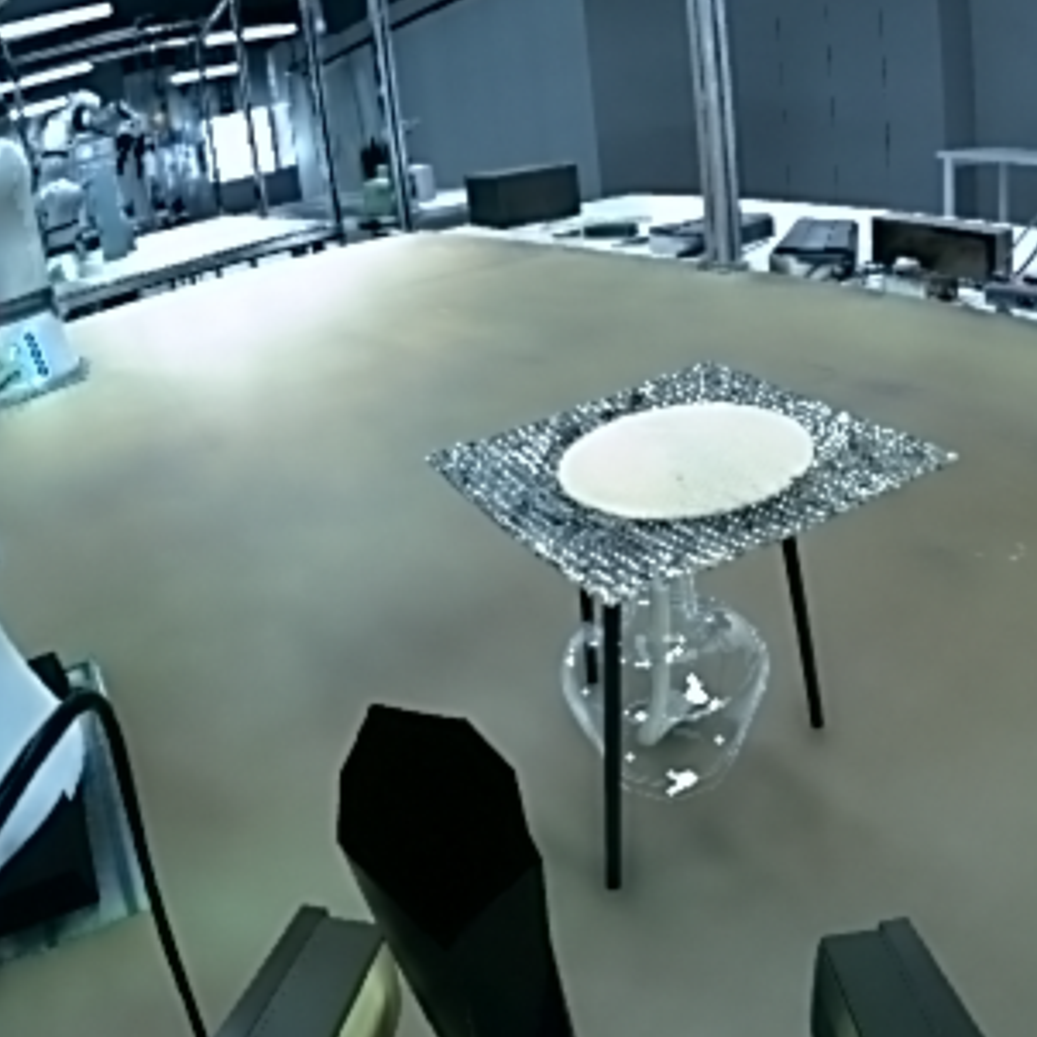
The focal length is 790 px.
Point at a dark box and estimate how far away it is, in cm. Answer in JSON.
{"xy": [503, 194], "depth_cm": 190.0}
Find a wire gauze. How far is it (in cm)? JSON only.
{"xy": [688, 472], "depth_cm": 23.5}
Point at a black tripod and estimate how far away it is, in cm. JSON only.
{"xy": [609, 702], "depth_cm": 22.1}
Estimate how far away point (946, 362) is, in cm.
70.0
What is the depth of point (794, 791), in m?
0.273
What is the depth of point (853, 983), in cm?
9.0
